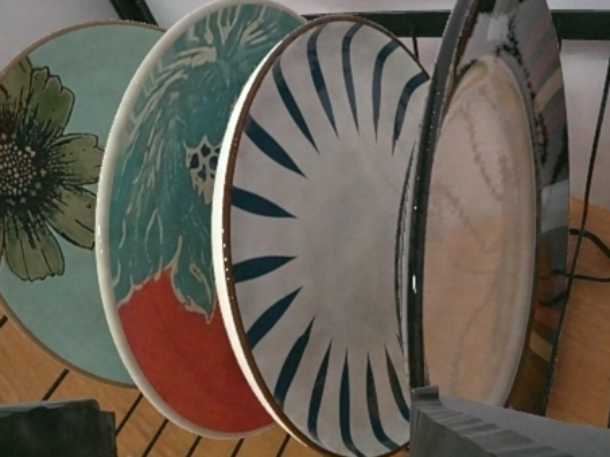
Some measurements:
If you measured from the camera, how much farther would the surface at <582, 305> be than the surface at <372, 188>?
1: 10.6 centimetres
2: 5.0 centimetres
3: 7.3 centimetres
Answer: 2
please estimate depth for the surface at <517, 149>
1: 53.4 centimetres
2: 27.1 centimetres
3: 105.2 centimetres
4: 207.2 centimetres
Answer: 2
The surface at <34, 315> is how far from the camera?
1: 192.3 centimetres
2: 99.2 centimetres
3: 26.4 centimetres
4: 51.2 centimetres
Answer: 3
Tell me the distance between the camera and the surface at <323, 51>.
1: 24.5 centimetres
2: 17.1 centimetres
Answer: 1
